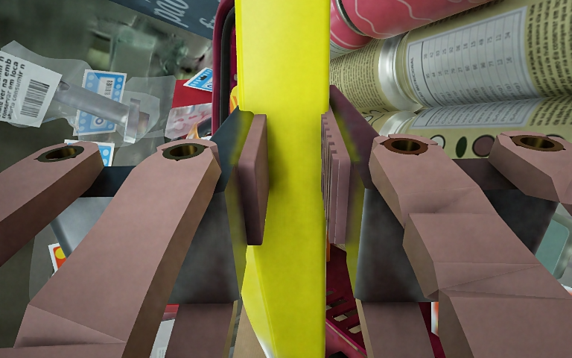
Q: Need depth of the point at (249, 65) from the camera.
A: Approx. 79mm.
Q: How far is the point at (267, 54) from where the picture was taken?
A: Approx. 78mm.
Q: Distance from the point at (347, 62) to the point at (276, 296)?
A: Approx. 218mm.
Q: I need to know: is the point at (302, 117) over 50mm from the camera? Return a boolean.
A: True
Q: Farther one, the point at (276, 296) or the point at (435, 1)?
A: The point at (435, 1).
